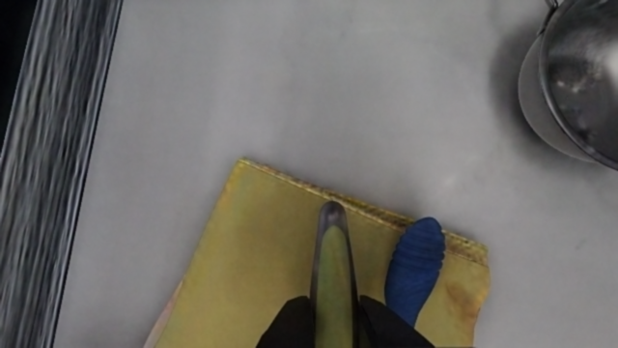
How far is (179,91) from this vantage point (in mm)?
124

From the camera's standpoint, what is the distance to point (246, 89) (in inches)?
4.91

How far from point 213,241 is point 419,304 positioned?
0.107 metres

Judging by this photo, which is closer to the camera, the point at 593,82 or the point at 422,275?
the point at 422,275

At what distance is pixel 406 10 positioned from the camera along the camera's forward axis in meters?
0.129

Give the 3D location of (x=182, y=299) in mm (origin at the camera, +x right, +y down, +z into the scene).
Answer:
(-66, 65, 107)

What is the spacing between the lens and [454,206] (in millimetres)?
122

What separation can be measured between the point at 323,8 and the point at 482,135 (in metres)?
0.126

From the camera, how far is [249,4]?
12.8 centimetres

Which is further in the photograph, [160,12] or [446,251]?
[160,12]

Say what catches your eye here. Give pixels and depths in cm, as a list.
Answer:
- blue-handled spoon (418, 240): 9.3 cm

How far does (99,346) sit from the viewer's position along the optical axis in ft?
0.376

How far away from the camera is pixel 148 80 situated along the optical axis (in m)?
0.124

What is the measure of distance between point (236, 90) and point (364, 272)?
0.419 ft

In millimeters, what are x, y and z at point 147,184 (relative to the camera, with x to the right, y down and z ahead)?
(-95, 6, 120)

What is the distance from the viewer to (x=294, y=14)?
0.128 m

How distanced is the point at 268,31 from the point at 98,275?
0.175 metres

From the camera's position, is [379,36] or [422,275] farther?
[379,36]
